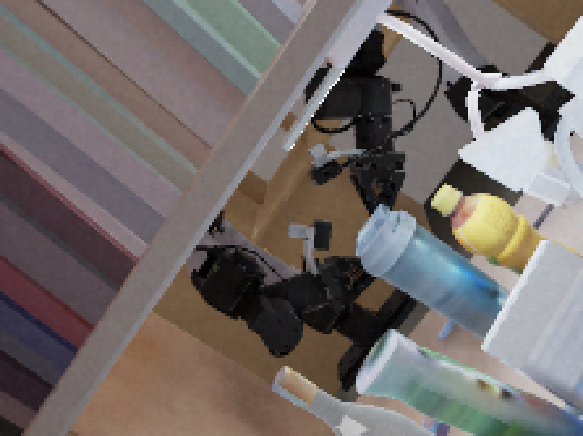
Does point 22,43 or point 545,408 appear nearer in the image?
point 22,43

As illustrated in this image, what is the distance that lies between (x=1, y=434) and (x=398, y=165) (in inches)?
25.71

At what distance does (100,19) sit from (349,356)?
99.8 centimetres

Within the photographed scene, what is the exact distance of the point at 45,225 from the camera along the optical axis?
0.67 metres

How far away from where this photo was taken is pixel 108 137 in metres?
0.62

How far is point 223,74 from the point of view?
1.968 ft

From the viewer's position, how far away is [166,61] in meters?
0.62

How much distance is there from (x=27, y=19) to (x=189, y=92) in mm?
136

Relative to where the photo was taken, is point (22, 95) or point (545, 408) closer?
point (22, 95)

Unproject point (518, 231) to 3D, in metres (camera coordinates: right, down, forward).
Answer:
(0.250, 0.014, 0.900)

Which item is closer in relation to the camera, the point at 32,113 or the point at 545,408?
the point at 32,113

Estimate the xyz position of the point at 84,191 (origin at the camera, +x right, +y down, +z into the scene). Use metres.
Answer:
(-0.165, -0.021, 0.644)

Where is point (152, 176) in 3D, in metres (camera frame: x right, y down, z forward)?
(-0.108, -0.033, 0.632)

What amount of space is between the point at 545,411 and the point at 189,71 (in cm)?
43.5

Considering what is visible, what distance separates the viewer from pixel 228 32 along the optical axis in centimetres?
60.6

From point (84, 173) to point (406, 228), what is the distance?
0.53 metres

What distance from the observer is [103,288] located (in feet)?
2.21

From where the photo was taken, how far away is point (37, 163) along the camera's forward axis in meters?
0.64

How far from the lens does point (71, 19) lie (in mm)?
615

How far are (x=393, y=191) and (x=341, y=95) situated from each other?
16.1 centimetres

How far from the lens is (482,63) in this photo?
1.28m
